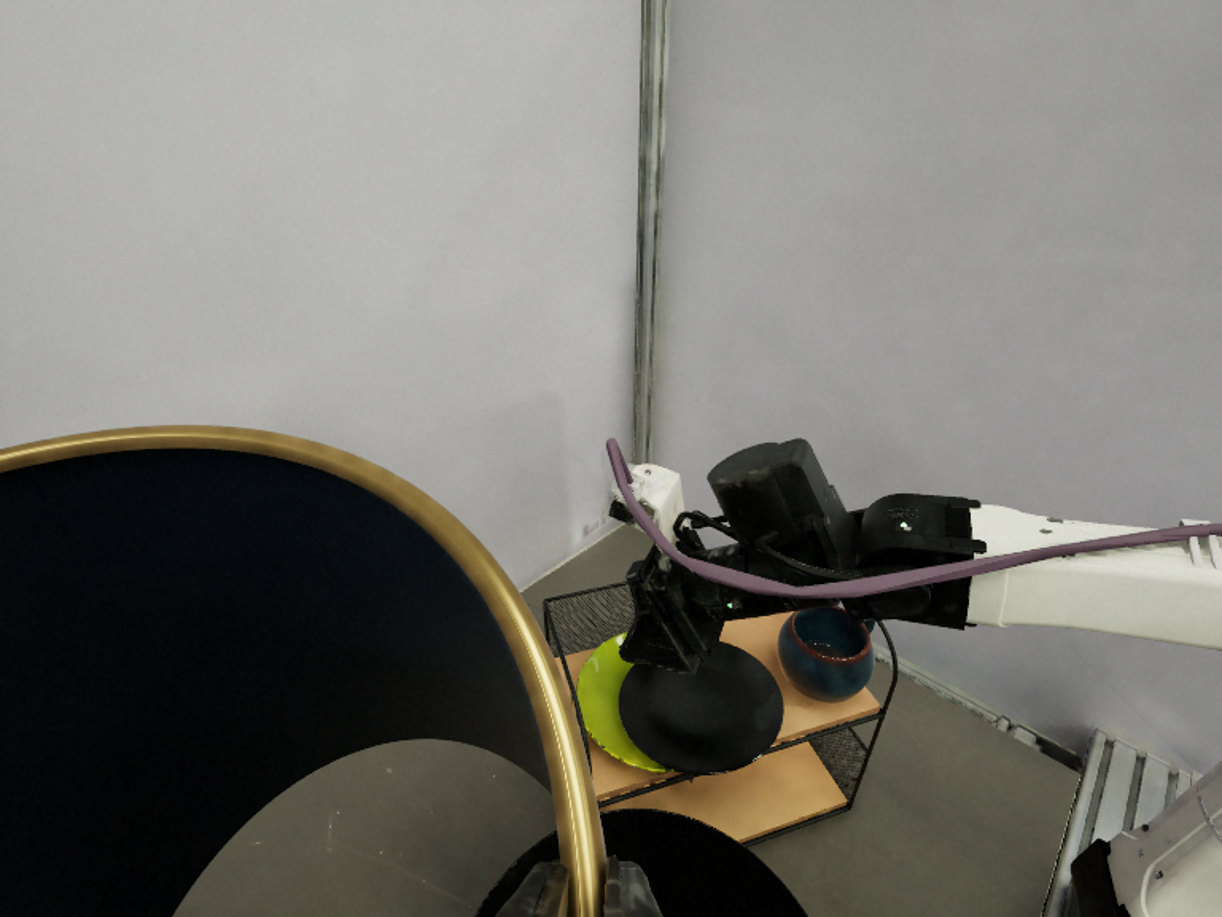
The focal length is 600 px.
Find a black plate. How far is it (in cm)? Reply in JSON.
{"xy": [694, 728], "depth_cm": 52.9}
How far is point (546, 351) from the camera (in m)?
0.851
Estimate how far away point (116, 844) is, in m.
0.254
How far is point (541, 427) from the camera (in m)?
0.898
